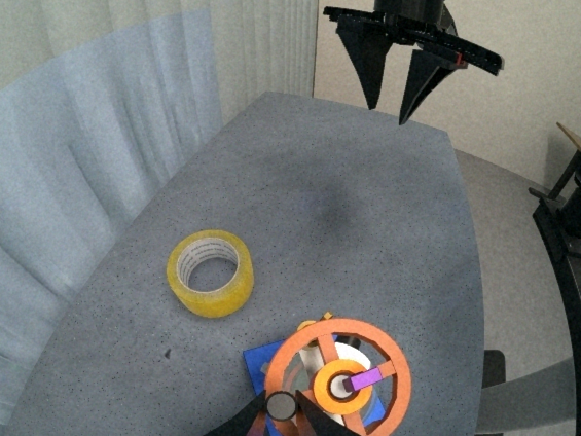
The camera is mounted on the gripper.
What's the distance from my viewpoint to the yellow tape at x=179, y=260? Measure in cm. 29.8 cm
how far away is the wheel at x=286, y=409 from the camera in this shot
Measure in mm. 96 mm
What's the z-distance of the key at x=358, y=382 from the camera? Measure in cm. 11.6 cm
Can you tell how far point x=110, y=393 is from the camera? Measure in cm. 21.0 cm
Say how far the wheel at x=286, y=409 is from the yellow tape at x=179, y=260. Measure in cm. 24.7 cm
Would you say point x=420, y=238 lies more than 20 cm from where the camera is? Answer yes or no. yes
